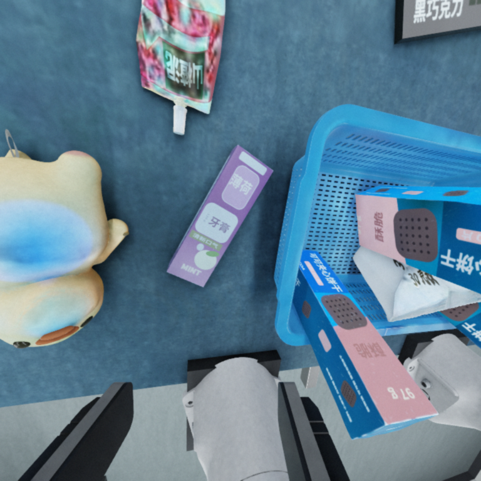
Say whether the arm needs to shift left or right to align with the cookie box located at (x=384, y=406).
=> right
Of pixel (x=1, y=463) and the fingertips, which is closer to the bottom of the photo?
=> pixel (x=1, y=463)
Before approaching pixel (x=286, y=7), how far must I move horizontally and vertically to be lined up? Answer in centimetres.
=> right: 7.1 cm, up: 34.1 cm
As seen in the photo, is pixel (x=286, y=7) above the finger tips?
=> yes
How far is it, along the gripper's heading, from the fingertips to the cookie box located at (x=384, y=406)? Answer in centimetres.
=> 5.7 cm
